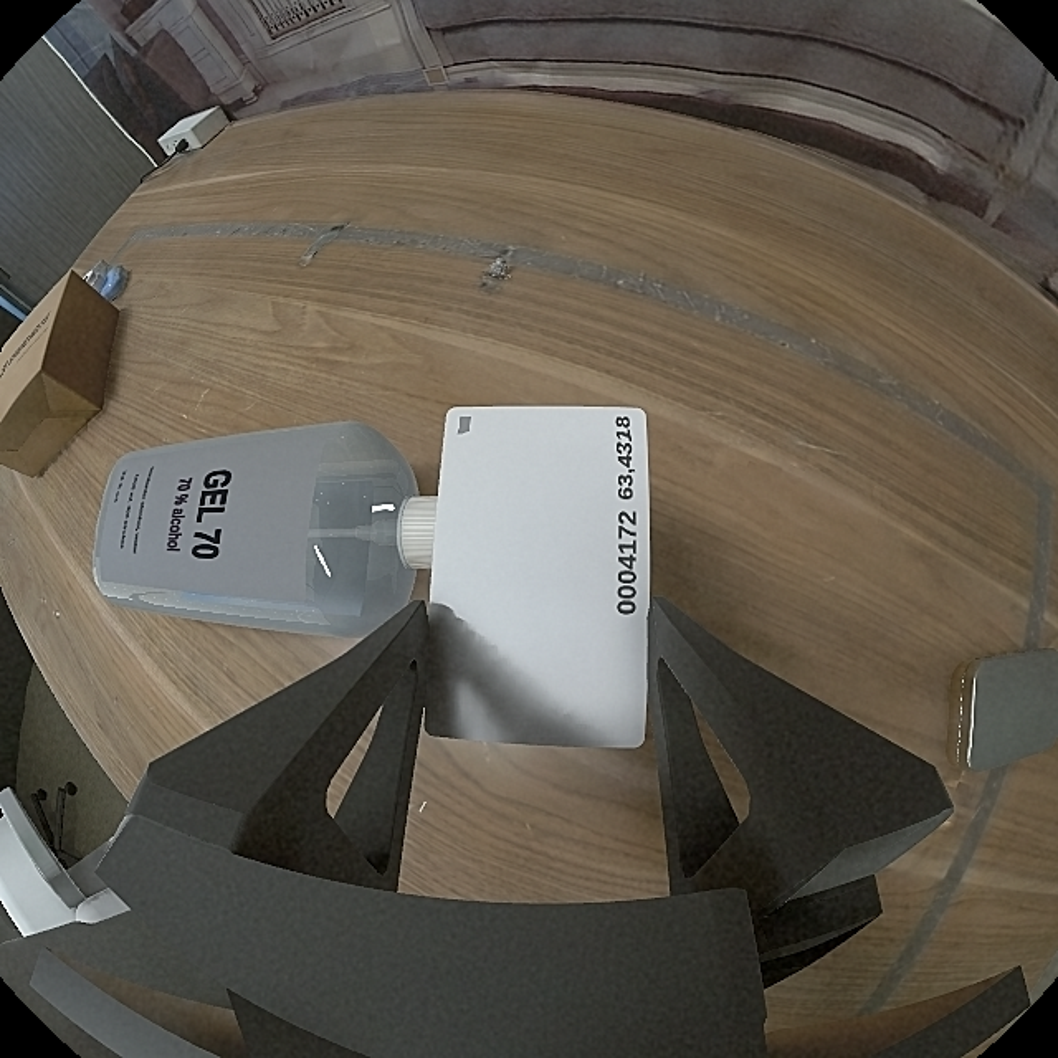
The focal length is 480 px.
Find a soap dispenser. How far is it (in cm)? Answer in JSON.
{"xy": [328, 519], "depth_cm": 17.0}
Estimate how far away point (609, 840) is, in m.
0.19
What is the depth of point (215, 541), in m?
0.17
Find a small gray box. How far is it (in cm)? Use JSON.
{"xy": [1000, 711], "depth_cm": 15.2}
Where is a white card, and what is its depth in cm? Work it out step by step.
Position in the image: (544, 516)
Opposite edges: (534, 745), (541, 406)
Size in pixels = √((541 - 534)² + (745 - 406)²) = 339 px
Real size ≈ 8.7 cm
Distance = focal length × real size / size in pixels = 480 × 8.7 / 339 = 12.3 cm
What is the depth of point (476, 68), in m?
0.35
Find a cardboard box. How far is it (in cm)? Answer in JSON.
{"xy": [71, 361], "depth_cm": 27.6}
